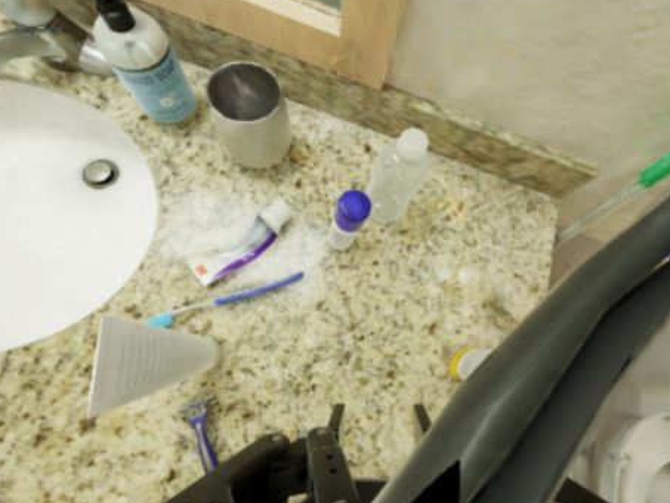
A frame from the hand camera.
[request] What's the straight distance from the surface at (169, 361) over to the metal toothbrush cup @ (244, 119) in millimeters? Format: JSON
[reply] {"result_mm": 321}
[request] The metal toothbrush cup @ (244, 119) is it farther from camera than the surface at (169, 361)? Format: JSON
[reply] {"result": true}
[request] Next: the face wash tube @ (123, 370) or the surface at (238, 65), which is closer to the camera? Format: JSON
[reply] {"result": "face wash tube @ (123, 370)"}
